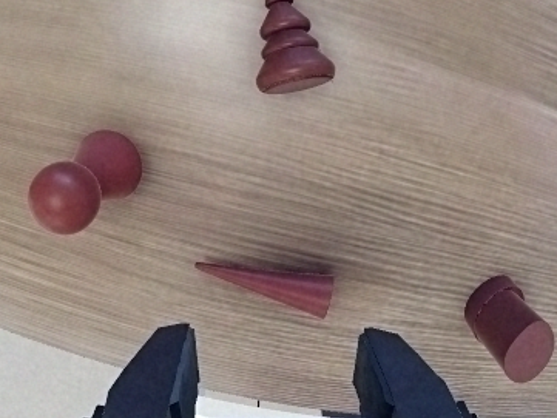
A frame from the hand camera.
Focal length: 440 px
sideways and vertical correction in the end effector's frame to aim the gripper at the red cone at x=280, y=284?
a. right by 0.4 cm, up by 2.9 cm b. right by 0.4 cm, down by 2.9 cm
b

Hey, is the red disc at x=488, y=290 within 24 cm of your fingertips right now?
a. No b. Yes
b

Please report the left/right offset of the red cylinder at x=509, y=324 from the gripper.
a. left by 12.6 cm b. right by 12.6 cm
b

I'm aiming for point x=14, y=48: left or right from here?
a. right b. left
b

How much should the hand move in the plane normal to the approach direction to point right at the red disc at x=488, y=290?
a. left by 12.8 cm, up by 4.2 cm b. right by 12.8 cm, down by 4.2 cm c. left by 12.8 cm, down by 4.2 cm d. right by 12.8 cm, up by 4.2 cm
b

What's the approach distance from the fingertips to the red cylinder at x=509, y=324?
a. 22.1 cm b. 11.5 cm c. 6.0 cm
c

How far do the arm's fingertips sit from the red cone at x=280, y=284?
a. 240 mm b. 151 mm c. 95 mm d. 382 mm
c

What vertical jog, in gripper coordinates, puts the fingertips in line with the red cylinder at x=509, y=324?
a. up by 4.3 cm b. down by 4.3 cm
b

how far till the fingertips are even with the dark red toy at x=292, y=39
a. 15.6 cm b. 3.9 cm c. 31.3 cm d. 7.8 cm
d

